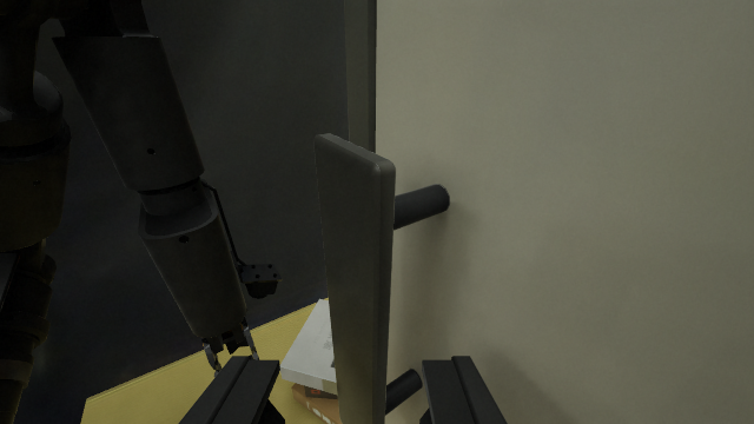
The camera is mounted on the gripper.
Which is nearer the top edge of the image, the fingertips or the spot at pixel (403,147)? The spot at pixel (403,147) is closer to the top edge than the fingertips.
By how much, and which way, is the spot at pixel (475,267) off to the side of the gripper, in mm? About 36 mm right, I think.
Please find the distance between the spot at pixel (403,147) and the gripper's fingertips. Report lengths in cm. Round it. About 8 cm.
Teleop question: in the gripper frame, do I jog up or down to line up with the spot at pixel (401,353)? Go down.
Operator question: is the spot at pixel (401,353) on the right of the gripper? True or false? true
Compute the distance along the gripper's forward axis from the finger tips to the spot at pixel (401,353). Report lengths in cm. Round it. Around 6 cm forward.
